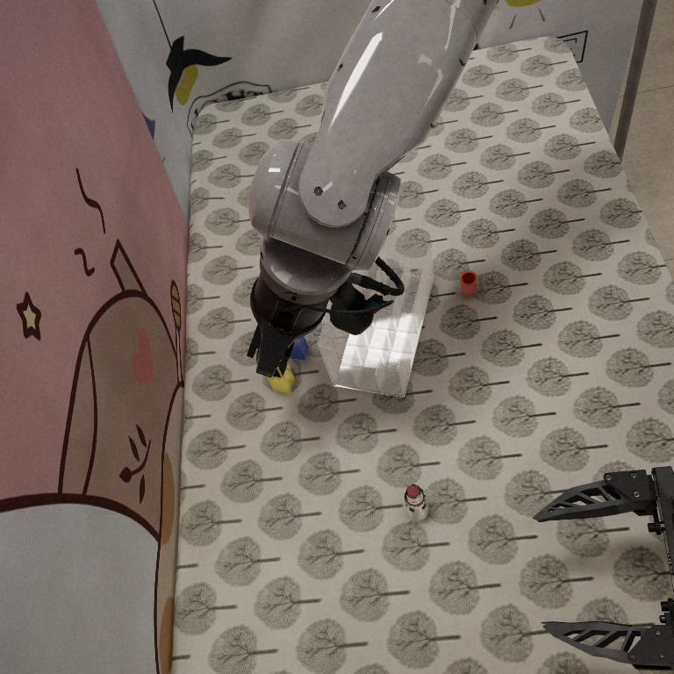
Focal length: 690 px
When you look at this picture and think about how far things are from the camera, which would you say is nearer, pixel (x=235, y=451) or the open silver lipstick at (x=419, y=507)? open silver lipstick at (x=419, y=507)
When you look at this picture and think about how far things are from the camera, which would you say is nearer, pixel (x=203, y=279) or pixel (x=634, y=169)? pixel (x=203, y=279)
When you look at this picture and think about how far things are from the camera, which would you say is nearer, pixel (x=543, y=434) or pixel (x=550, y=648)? pixel (x=550, y=648)
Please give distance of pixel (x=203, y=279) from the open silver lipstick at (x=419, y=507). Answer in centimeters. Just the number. 44.6
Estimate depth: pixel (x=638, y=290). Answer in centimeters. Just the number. 82.3
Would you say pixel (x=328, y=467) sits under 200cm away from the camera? yes
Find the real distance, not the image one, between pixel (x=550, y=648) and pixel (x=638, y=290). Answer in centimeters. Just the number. 42.0
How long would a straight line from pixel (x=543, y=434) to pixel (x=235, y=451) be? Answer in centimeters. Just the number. 34.6
